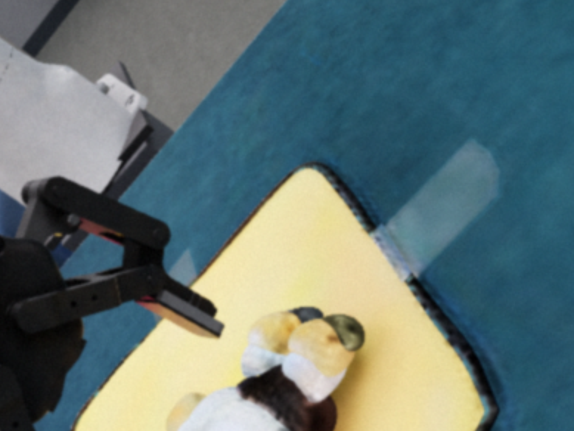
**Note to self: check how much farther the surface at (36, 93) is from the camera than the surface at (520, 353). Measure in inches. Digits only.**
17.0

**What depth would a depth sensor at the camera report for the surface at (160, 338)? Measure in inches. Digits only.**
25.3

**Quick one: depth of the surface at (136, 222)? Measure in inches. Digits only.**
14.1

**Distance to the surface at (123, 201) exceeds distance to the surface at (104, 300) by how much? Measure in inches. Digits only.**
19.3

